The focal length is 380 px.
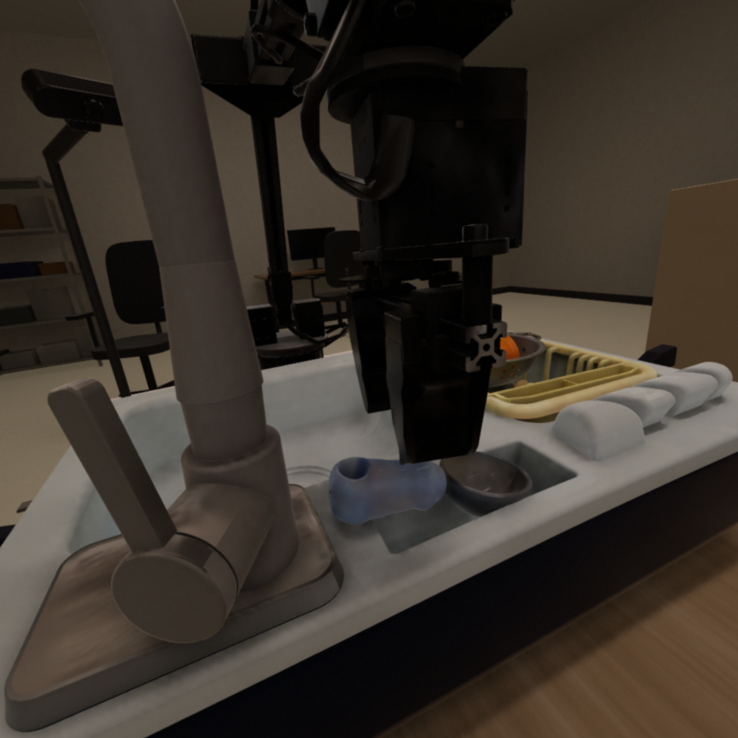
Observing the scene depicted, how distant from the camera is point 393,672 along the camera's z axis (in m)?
0.128

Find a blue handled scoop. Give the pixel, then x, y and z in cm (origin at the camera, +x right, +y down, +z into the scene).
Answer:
(358, 504), at (-0.4, 4.7, 13.1)

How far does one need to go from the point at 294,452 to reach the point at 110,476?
0.253m

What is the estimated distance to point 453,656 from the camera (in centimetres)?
14.0

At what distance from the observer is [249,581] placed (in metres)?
0.108

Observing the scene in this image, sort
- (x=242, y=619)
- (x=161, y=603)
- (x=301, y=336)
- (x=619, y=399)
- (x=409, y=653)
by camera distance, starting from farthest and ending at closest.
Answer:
(x=301, y=336) → (x=619, y=399) → (x=409, y=653) → (x=242, y=619) → (x=161, y=603)

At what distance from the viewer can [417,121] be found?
0.101 m

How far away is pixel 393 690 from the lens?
0.430ft

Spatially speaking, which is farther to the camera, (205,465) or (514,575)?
(514,575)

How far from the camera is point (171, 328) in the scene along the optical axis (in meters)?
0.093

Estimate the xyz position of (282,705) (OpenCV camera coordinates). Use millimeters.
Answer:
(-26, 101, 112)

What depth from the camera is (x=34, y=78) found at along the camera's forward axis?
12.82 inches

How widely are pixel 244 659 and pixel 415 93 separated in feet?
0.509

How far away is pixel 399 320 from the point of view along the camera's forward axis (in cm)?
9.3

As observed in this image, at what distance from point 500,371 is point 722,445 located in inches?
5.09

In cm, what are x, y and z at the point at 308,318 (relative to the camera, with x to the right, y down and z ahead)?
(-7.8, -6.5, 48.5)

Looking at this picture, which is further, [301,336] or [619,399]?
[301,336]

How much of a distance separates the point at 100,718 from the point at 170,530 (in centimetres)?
5.2
